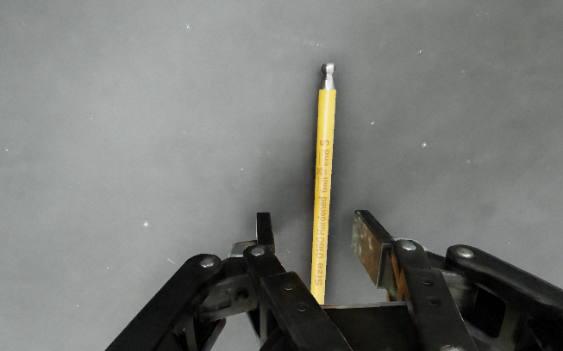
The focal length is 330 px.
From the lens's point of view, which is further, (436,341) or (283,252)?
(283,252)

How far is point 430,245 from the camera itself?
19.2 centimetres

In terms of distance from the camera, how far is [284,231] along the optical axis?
0.181 m

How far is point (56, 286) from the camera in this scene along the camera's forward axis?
179 millimetres

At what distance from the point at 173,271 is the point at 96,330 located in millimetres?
64

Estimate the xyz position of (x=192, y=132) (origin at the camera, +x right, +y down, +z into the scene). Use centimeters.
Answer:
(-4.4, -2.1, 16.0)

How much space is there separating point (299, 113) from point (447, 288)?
100 mm

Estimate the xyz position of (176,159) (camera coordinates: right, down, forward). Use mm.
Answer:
(-53, -8, 164)

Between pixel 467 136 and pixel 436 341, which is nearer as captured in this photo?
pixel 436 341

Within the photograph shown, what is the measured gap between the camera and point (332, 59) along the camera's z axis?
0.514 feet

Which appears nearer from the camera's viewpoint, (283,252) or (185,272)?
(185,272)

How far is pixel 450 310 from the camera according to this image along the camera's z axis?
87mm

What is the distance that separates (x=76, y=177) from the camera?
0.161 m

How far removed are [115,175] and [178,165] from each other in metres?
0.033

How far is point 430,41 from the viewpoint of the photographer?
15.9 centimetres

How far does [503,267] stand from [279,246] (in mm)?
103

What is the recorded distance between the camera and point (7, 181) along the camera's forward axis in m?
0.159
